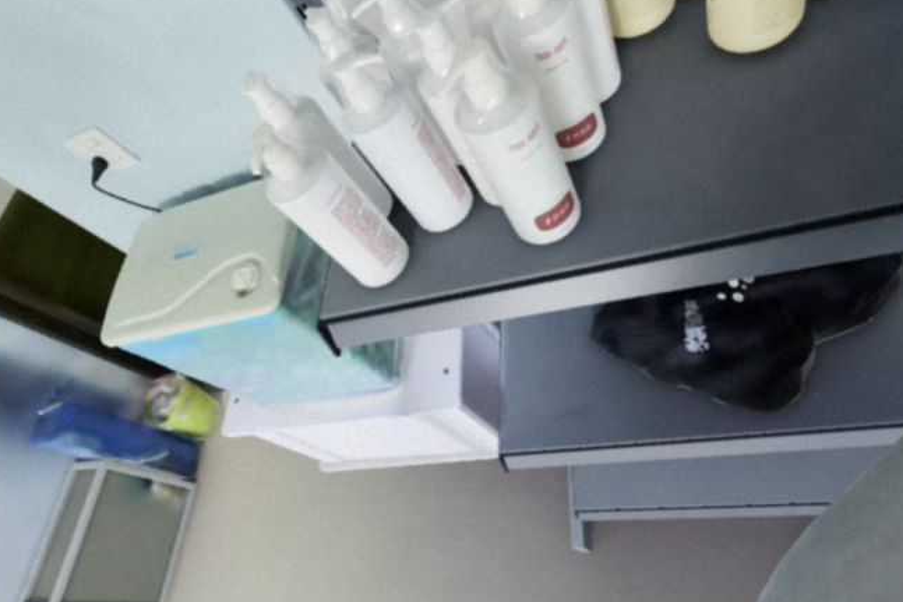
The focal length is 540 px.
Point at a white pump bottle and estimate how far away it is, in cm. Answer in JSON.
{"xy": [306, 200], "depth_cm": 41.0}
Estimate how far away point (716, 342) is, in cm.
74.2
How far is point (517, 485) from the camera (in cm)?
153.7
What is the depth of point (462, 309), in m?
0.47
